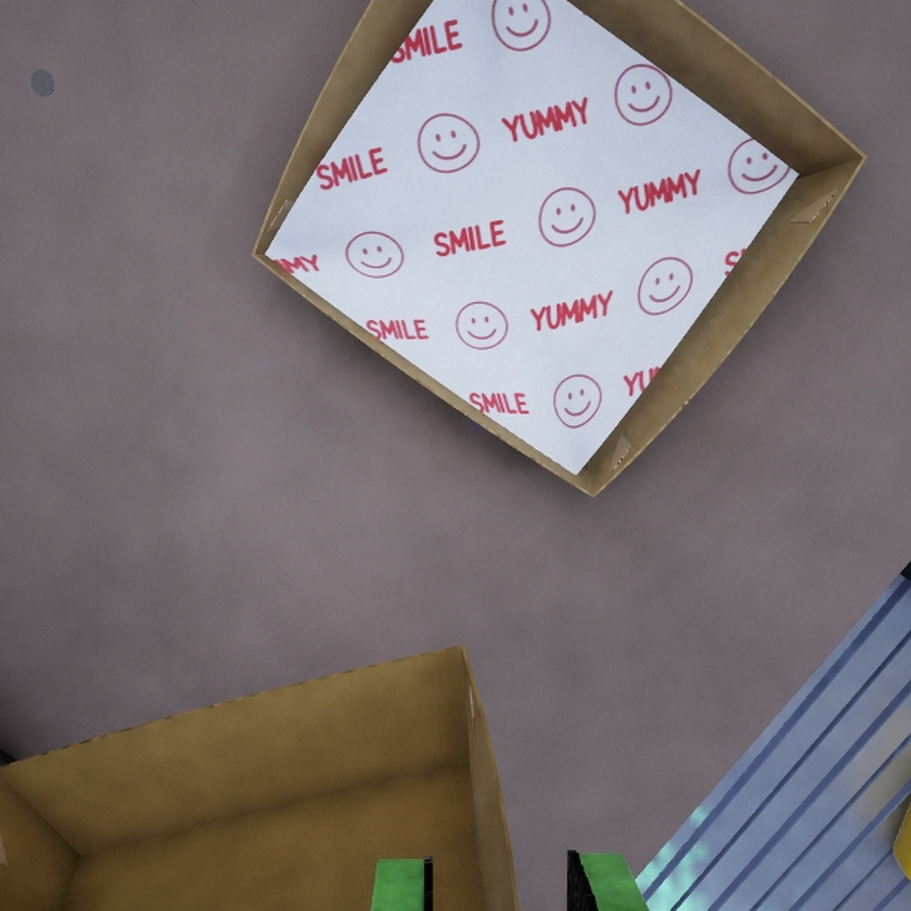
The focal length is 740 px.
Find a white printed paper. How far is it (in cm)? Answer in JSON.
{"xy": [477, 243], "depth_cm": 26.2}
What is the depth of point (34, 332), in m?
0.30
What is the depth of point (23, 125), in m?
0.28
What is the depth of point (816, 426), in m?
0.27
